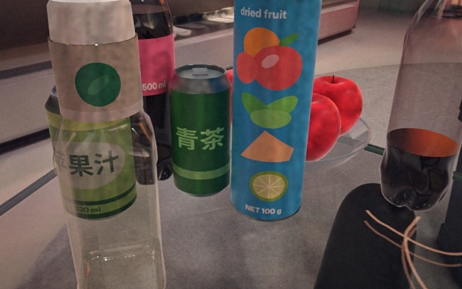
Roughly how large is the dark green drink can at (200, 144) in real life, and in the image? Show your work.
Physical size ≈ 12.7 cm
Endpoints: (200, 63), (200, 197)
Size in the image = 197 - 63 = 134 px
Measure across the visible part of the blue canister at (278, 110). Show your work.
Physical size ≈ 6.5 cm
Endpoints: (232, 109), (310, 111)
Size in the image = √((310 - 232)² + (111 - 109)²) = 78 px
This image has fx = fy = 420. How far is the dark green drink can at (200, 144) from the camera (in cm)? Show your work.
Distance = focal length · physical size / size in the image = 420 · 12.7 / 134 = 39.8 cm
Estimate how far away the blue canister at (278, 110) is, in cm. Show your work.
Distance = focal length · physical size / size in the image = 420 · 6.5 / 78 = 35.0 cm
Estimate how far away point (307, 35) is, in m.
0.313
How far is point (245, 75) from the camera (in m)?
0.330
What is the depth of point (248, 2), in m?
0.305
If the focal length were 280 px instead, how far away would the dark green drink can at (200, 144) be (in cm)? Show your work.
Distance = focal length · physical size / size in the image = 280 · 12.7 / 134 = 26.5 cm
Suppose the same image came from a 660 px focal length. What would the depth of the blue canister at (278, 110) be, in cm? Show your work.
Distance = focal length · physical size / size in the image = 660 · 6.5 / 78 = 55.0 cm
